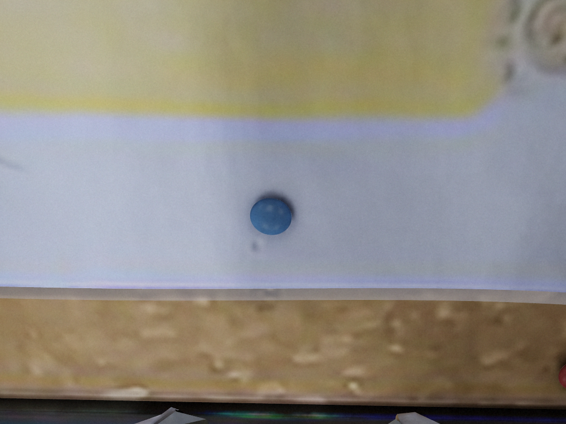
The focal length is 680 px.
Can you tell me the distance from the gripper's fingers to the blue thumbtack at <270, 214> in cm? 7.5
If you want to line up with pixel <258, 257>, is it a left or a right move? left
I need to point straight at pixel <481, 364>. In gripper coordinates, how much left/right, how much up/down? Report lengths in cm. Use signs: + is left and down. -4.4, 6.4
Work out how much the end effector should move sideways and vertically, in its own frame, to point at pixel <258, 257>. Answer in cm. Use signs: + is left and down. 1.4, 3.0
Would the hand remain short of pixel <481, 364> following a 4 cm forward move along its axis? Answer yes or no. yes
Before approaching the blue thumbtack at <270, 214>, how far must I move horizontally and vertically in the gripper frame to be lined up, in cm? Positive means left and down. 1.0, 1.6
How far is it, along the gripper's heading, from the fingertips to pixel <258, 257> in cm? 7.5
